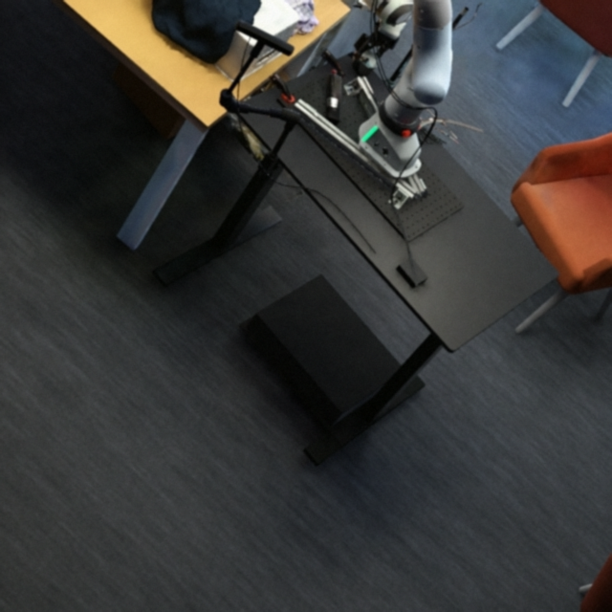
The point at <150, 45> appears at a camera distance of 480cm.
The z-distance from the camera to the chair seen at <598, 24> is 647cm.
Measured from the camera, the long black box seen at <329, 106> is 479cm away.
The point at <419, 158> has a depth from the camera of 489cm.
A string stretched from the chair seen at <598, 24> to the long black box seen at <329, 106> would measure 211cm.
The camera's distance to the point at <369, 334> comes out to 537cm.
